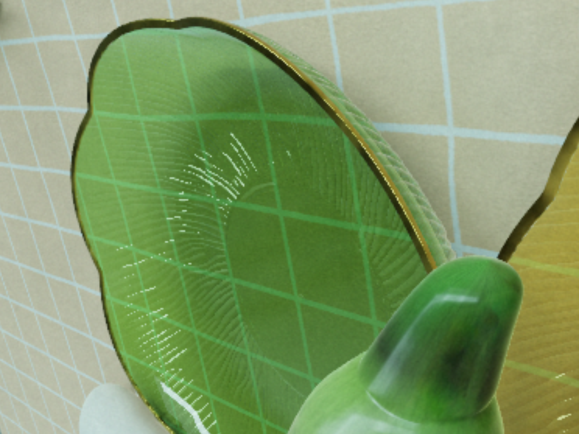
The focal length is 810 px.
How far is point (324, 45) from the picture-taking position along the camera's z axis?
0.963ft

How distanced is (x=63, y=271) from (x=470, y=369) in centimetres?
50.6

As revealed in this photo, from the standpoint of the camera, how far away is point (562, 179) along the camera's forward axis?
18.9 centimetres

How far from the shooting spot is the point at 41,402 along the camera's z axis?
0.719m

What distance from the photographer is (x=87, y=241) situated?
0.415 m

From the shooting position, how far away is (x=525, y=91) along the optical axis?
234 millimetres

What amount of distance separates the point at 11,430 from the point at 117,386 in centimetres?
38.2

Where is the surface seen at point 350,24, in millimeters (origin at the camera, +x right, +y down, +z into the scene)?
(21, -64, 280)

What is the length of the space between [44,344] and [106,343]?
0.422 ft

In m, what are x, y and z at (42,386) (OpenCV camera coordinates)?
(-0.211, 0.146, 0.699)

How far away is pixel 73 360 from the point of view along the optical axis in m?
0.613

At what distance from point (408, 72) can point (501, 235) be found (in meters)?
0.061

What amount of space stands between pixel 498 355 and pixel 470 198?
17.2cm

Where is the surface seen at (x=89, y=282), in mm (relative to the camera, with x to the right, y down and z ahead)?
(-130, 43, 536)

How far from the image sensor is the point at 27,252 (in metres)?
0.610

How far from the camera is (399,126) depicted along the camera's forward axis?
277 mm

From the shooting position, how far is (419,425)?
93mm
